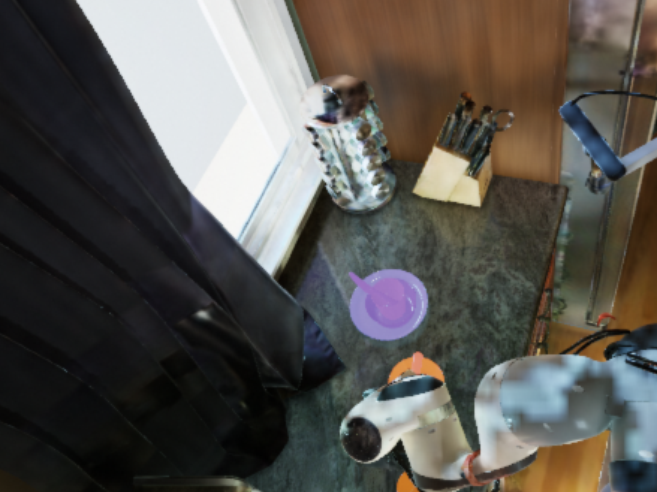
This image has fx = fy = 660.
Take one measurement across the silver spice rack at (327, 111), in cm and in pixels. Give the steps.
Real span ≈ 36.6 cm
Edge pixels: (326, 78), (369, 212)
Span in pixels = √((369 - 326)² + (212 - 78)²) = 141 px
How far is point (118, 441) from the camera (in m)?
1.110
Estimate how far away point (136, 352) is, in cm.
108.6
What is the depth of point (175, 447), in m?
1.299
